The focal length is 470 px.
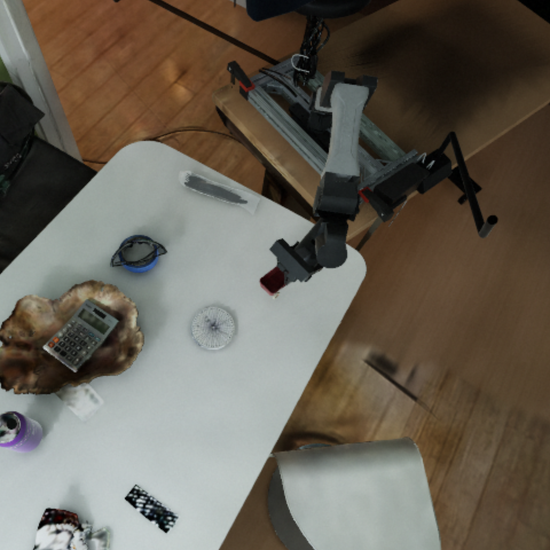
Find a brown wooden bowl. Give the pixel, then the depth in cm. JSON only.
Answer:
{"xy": [28, 370], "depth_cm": 94.7}

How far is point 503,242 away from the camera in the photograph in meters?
2.241

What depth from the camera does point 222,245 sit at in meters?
1.195

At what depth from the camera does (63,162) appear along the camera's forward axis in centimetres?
150.2

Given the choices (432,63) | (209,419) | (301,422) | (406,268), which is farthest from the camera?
(406,268)

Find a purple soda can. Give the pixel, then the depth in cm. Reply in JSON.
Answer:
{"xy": [17, 438], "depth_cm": 82.6}

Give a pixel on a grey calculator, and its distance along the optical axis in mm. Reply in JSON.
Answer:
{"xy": [73, 334], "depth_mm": 1007}

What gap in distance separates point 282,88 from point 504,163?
5.112ft

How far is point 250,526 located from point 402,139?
134.1cm

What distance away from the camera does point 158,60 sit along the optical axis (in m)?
2.500

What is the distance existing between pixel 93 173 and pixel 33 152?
21.5 cm

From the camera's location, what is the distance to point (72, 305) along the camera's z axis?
1039 mm

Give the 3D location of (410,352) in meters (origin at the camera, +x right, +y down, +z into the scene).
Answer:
(0.547, 0.315, 1.930)

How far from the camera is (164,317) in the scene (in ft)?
3.565

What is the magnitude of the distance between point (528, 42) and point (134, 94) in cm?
173.1

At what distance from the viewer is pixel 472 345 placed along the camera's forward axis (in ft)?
6.499

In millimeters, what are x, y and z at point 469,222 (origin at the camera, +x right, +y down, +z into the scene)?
(906, -242, 2267)

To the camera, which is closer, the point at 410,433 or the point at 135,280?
the point at 135,280

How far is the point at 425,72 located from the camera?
1556 millimetres

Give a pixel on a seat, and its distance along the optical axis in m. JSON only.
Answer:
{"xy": [334, 512], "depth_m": 1.115}

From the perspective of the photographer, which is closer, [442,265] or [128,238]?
[128,238]
